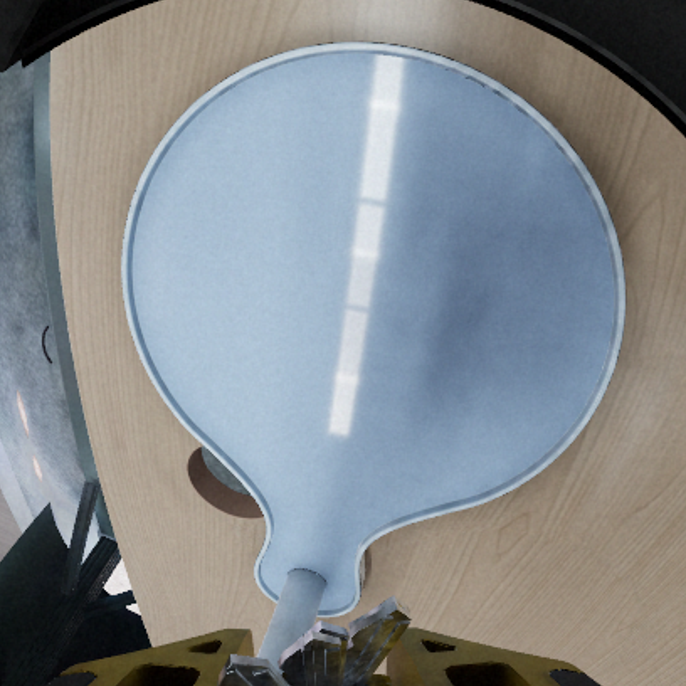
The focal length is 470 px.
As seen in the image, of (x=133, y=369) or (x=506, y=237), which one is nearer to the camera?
(x=506, y=237)

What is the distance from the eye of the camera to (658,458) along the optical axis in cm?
15.7

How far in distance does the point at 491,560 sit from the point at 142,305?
0.625ft

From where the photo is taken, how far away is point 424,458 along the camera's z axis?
0.550 feet

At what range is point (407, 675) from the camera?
0.07 metres

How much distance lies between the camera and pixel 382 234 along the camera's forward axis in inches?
5.34

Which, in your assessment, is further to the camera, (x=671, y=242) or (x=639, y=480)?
(x=639, y=480)

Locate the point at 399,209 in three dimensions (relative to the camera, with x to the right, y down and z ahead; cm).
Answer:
(1.6, -3.9, 13.1)

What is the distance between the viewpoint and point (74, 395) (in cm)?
104.2

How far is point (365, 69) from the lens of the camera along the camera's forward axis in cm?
11.5

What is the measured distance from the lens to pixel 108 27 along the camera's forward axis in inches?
4.99

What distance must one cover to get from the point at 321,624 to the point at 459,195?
11.3cm

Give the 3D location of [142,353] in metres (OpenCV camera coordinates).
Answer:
(-0.076, 0.002, 0.168)

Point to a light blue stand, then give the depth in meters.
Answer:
(416, 254), 0.136 meters

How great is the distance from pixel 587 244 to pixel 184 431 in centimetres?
17.7

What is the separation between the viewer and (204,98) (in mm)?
122

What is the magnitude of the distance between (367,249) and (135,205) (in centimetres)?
7.7
